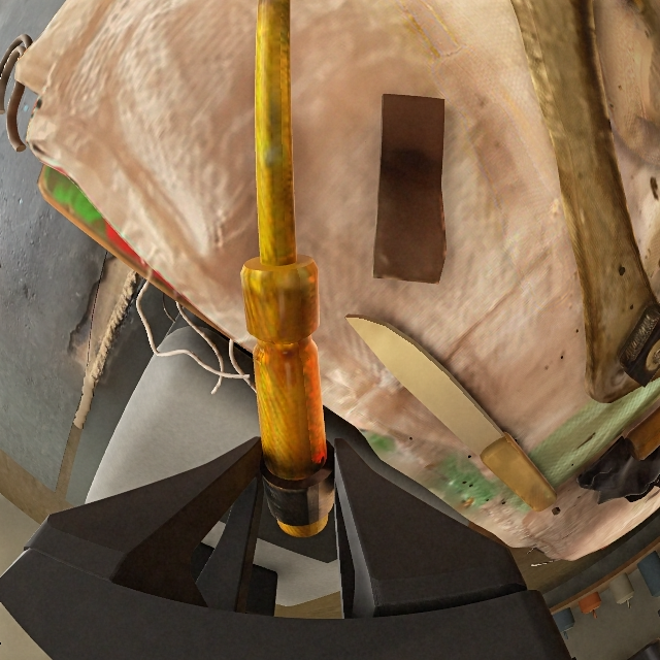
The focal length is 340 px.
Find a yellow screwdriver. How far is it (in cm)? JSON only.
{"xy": [270, 302], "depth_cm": 6.8}
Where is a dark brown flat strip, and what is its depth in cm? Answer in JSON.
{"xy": [396, 231], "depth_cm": 10.3}
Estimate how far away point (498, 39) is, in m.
0.074
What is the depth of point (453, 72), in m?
0.082
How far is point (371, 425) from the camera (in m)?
0.144
